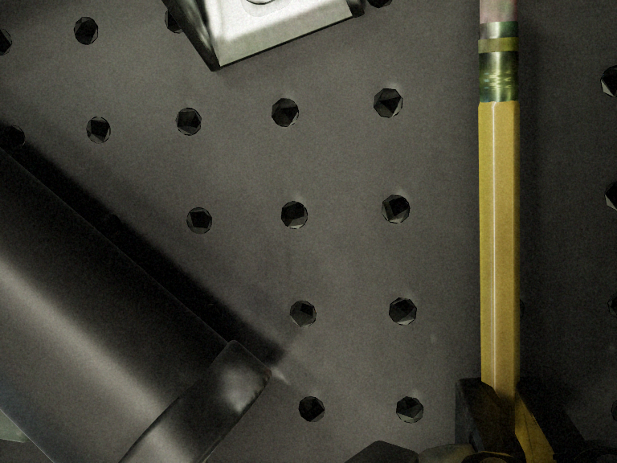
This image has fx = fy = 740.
Question: Tell me if the yellow pencil seen at (492,90) is nearer to the camera than 30 centimetres. (Y/N)
Answer: Y

Question: Can you tell how far pixel (168,51) is from the camera, in centimeters? Leave out the unit.
Answer: 18.6

Question: Need depth of pixel (18,321) from the camera. Answer in centimeters. Leave out the unit.
Answer: 15.8

Question: Tell me how far it is between pixel (168,51) and the yellow pencil seen at (492,90). Answer in centimeters. Leave out the unit.
Answer: 8.4

